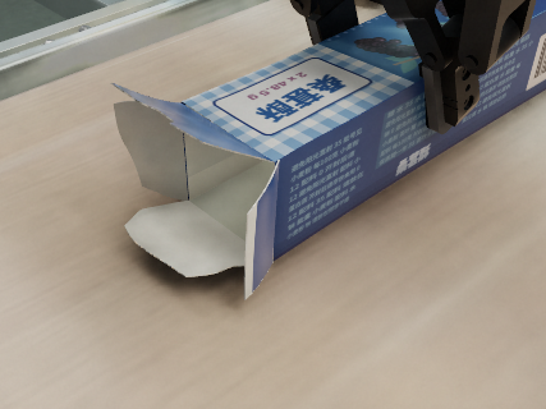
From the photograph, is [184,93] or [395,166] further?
[184,93]

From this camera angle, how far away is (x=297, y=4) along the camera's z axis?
29.8cm

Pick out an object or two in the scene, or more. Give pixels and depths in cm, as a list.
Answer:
- long open blue box (287,156): 23.7 cm

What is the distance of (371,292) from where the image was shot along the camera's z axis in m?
0.26

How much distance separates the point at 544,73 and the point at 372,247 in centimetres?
14.4

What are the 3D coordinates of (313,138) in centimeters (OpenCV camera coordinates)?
(1.4, -2.2, 24.3)

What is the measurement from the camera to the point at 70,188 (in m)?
0.31

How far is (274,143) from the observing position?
0.793 feet

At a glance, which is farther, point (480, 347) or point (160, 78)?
point (160, 78)

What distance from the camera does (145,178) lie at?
29.3cm

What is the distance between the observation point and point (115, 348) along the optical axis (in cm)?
24.1

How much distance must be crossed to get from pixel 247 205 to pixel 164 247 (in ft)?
0.15

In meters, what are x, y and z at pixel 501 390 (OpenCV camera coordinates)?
(0.071, 0.058, 0.223)

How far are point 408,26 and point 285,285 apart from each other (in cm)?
10.4

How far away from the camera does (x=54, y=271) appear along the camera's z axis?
0.27 metres

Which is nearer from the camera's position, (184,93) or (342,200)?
(342,200)

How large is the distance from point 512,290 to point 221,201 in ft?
0.39

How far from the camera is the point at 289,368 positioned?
0.23m
